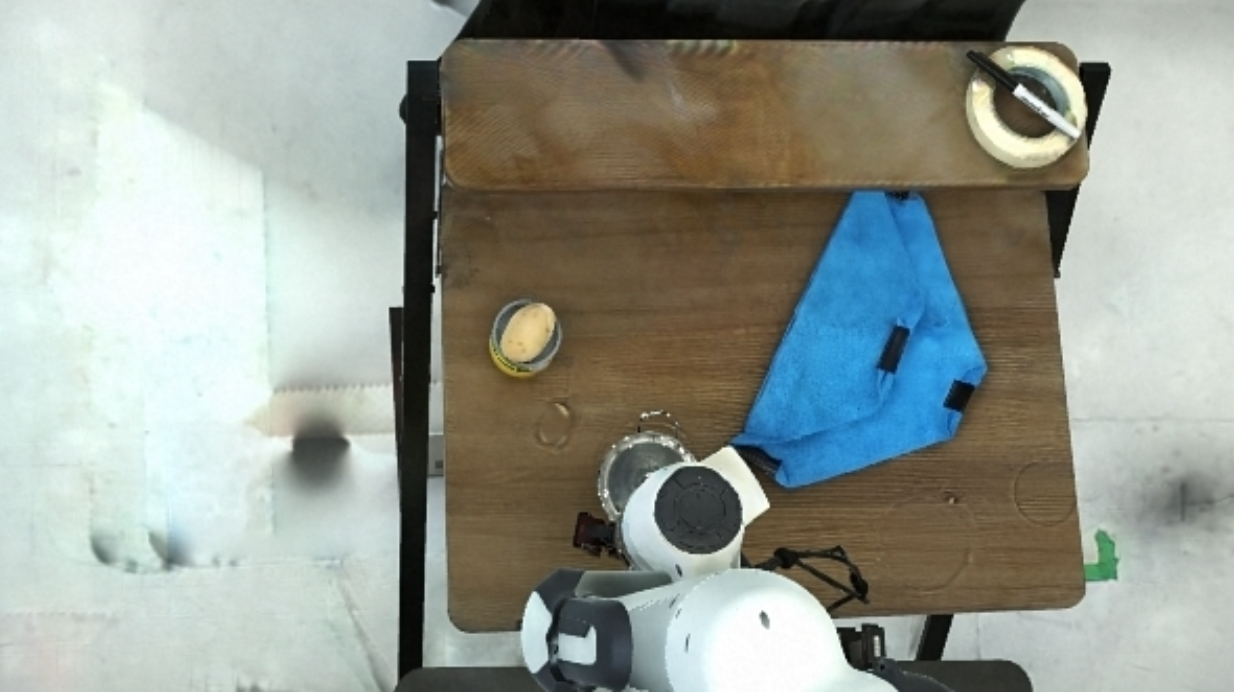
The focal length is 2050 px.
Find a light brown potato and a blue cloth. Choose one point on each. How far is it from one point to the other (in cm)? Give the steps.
Light brown potato: pixel (540, 325), depth ≈ 193.2 cm
Blue cloth: pixel (885, 366), depth ≈ 204.2 cm
Offset in the image plane ≈ 34.0 cm
Depth offset = 204.2 - 193.2 = 11.0 cm
Straight-line distance = √(offset in the image plane² + depth offset²) = √(34.0² + 11.0²) = 35.7 cm
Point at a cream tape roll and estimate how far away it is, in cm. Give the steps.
Position in the image: (990, 126)
Edge pixels: (966, 98), (1054, 159)
Size in pixels = √((1054 - 966)² + (159 - 98)²) = 107 px
True size ≈ 10.3 cm
Depth = focal length × true size / size in pixels = 2050 × 10.3 / 107 = 197.3 cm
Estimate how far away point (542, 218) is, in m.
2.045
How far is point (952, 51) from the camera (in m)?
2.024
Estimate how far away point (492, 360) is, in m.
1.998
